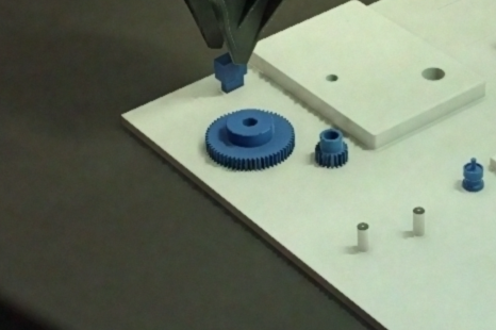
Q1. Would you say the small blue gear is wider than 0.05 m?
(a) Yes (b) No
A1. (b)

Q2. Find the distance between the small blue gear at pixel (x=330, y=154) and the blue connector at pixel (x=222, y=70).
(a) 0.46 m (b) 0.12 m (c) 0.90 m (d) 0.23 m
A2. (b)

